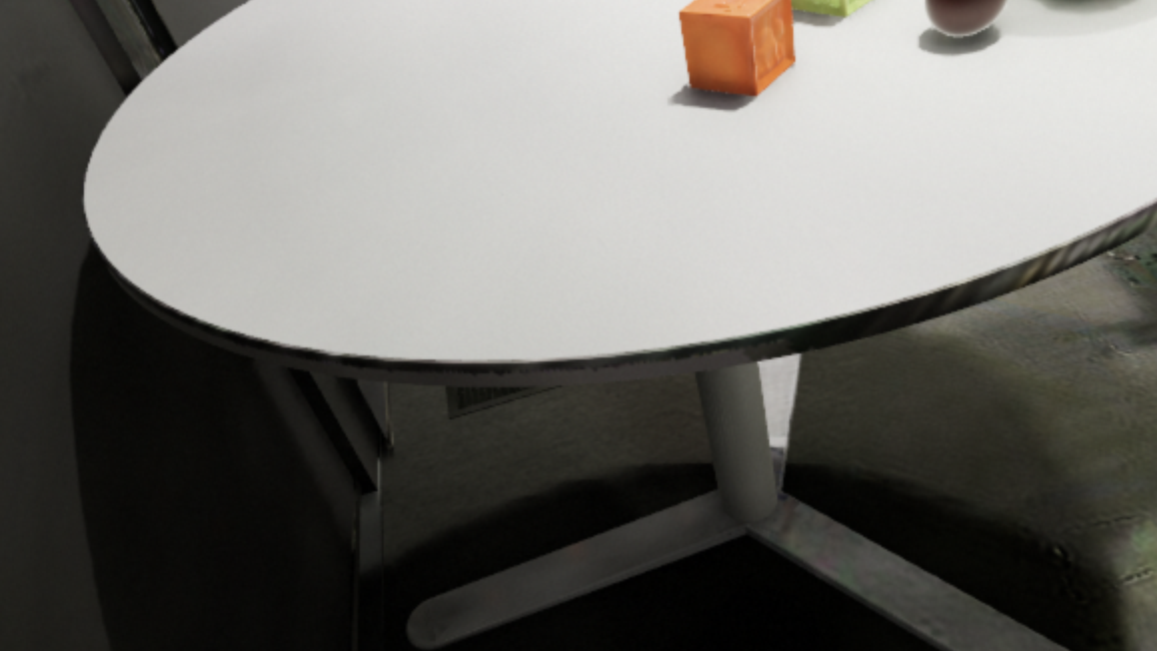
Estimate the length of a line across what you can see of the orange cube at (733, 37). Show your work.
True span ≈ 7.7 cm
Endpoints: (681, 37), (793, 37)
Apparent span = 793 − 681 = 112 px
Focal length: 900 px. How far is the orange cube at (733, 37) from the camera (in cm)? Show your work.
Distance from the camera = focal length × true span / apparent span = 900 × 7.7 / 112 = 61.9 cm
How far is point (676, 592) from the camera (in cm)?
118.4
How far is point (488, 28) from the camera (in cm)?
78.9
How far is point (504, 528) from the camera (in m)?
1.32
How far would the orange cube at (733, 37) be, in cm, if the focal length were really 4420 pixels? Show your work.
Distance from the camera = focal length × true span / apparent span = 4420 × 7.7 / 112 = 303.9 cm
